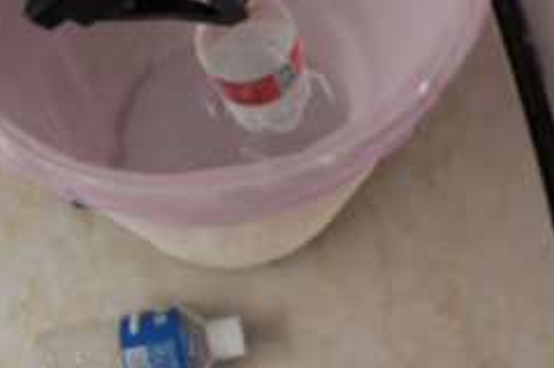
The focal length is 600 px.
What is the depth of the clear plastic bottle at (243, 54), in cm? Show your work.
True size ≈ 5.9 cm
Edge pixels: (206, 76), (295, 25)
Size in pixels = sqrt((295 - 206)^2 + (76 - 25)^2) = 103 px
Depth = focal length * true size / size in pixels = 600 * 5.9 / 103 = 34.4 cm
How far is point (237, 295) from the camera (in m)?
0.47
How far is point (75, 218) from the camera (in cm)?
49.0
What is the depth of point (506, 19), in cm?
61.8
